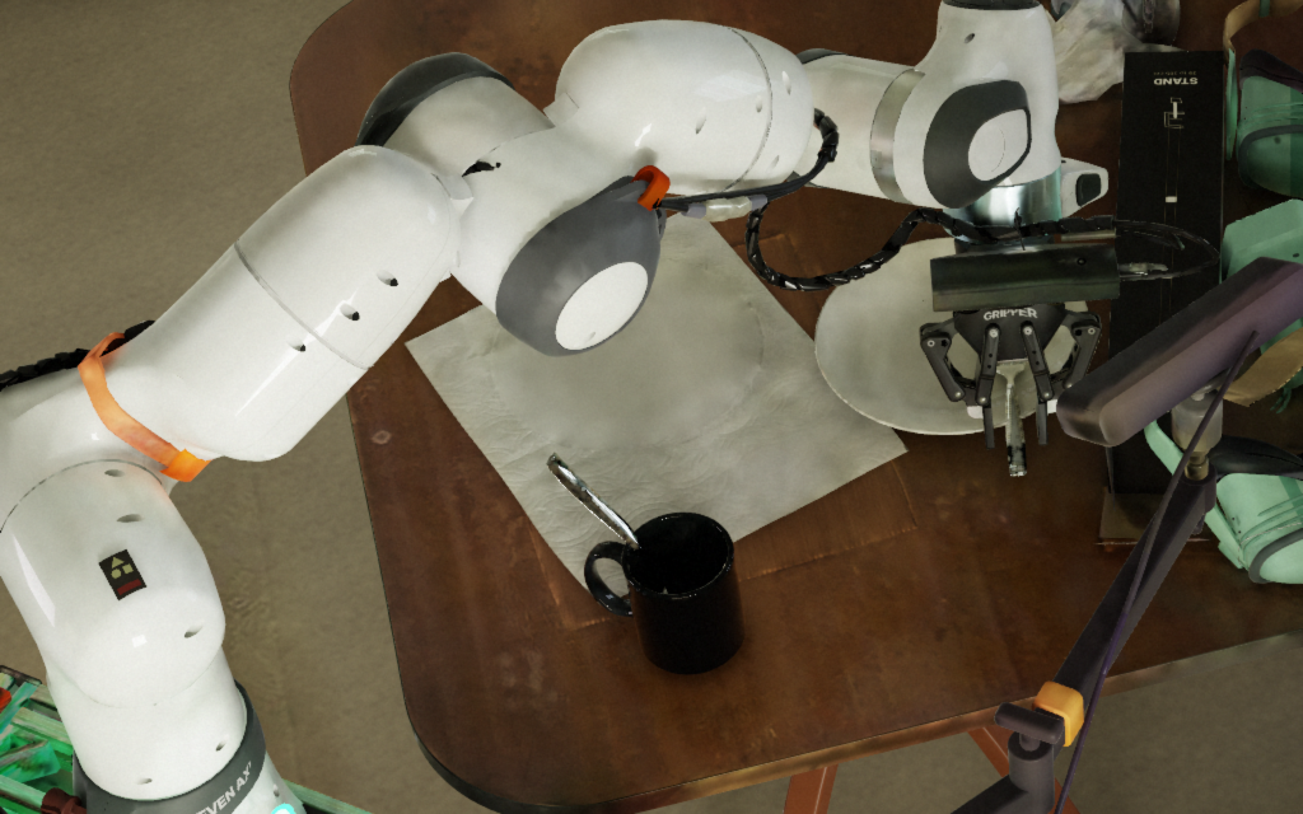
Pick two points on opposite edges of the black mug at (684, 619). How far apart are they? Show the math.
Actual size ≈ 12.0 cm
Endpoints: (642, 525), (708, 671)
Apparent size = sqrt((708 - 642)^2 + (671 - 525)^2) = 160 px
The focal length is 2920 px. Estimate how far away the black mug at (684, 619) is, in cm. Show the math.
Depth = focal length * actual size / apparent size = 2920 * 12.0 / 160 = 219.0 cm
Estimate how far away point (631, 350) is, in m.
2.411
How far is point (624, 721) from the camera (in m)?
2.151
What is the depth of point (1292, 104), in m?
2.376
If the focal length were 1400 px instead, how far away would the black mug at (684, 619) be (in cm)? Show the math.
Depth = focal length * actual size / apparent size = 1400 * 12.0 / 160 = 105.0 cm
